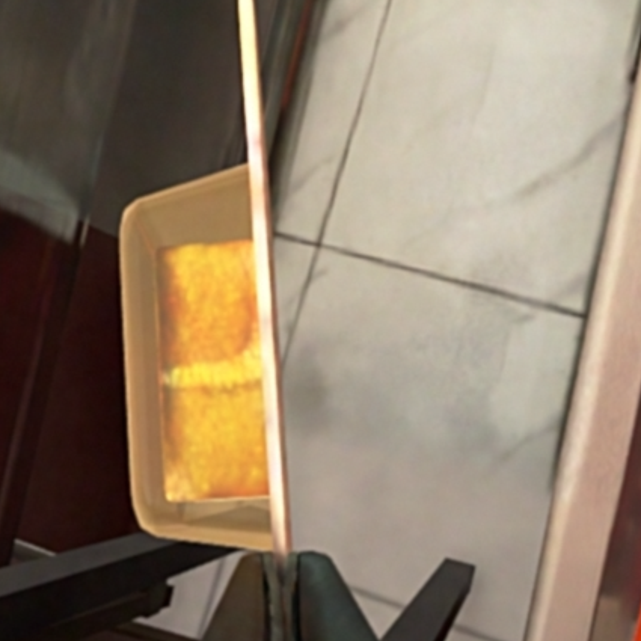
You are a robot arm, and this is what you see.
Find the depth of the spot at column 347, row 607. Answer: 3.3in.
How far back from the spot at column 306, row 588 is the spot at column 101, row 554 along the optical axis? Answer: 32.5in.
Is the spot at column 248, row 103 more remote from the camera than the spot at column 309, row 604? Answer: Yes.
How far is the spot at column 309, row 604 located from the spot at column 101, row 554? Answer: 34.6in.
